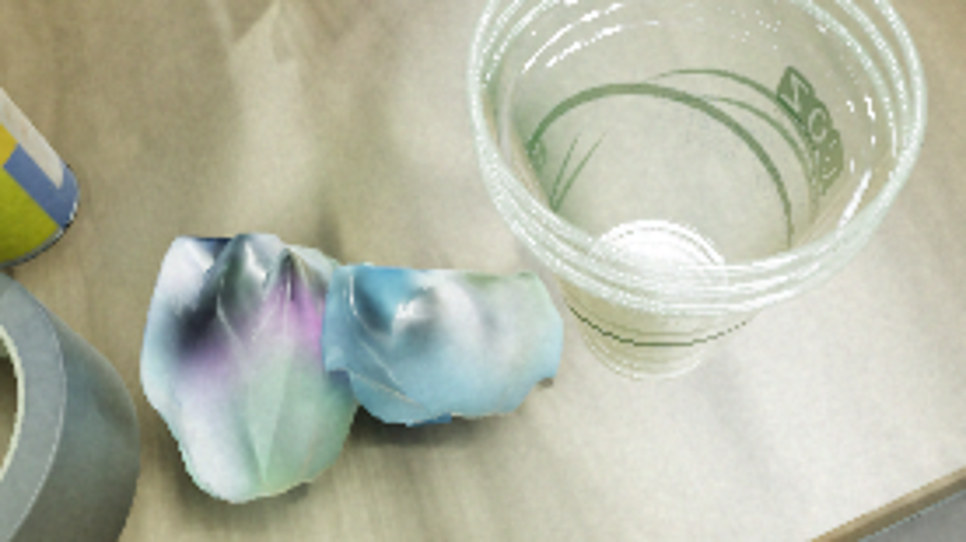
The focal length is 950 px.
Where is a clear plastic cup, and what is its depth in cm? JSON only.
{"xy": [628, 92], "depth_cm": 25.8}
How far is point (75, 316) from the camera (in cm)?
30.2
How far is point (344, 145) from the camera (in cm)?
33.7
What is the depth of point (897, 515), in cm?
27.7
